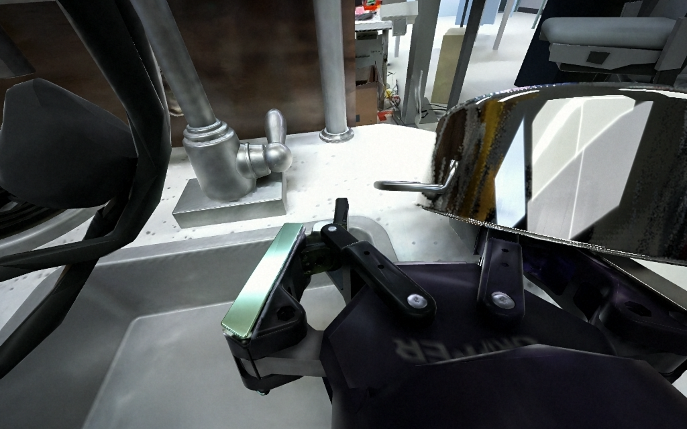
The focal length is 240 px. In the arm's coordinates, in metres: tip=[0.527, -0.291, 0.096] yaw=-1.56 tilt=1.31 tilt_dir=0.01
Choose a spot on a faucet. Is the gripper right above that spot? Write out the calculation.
Faucet: pixel (225, 188)
Going straight down, the gripper lands at: (392, 236)
Error right in the image ≈ -0.131 m
Error up in the image ≈ 0.025 m
Image right, in the arm's axes = (cos(yaw), sin(yaw)) = (cos(-1.56), sin(-1.56)) = (0.011, -1.000)
Image up, in the arm's axes = (-sin(yaw), cos(yaw)) = (1.000, 0.011)
Move = error right * image right + error up * image up = -0.131 * (0.011, -1.000) + 0.025 * (1.000, 0.011) = (0.024, 0.131) m
Goal = tip + move = (0.527, -0.291) + (0.024, 0.131) = (0.551, -0.160) m
Distance to move = sqrt(0.024^2 + 0.131^2) = 0.133 m
Lined up (within 0.02 m)? 0.133 >= 0.02, so no
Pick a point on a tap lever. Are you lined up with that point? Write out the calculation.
Tap lever: pixel (274, 125)
Going straight down, the gripper lands at: (392, 236)
Error right in the image ≈ -0.099 m
Error up in the image ≈ 0.086 m
Image right, in the arm's axes = (cos(yaw), sin(yaw)) = (cos(-1.56), sin(-1.56)) = (0.011, -1.000)
Image up, in the arm's axes = (-sin(yaw), cos(yaw)) = (1.000, 0.011)
Move = error right * image right + error up * image up = -0.099 * (0.011, -1.000) + 0.086 * (1.000, 0.011) = (0.085, 0.100) m
Goal = tip + move = (0.527, -0.291) + (0.085, 0.100) = (0.612, -0.191) m
Distance to move = sqrt(0.085^2 + 0.100^2) = 0.131 m
Lined up (within 0.02 m)? 0.131 >= 0.02, so no
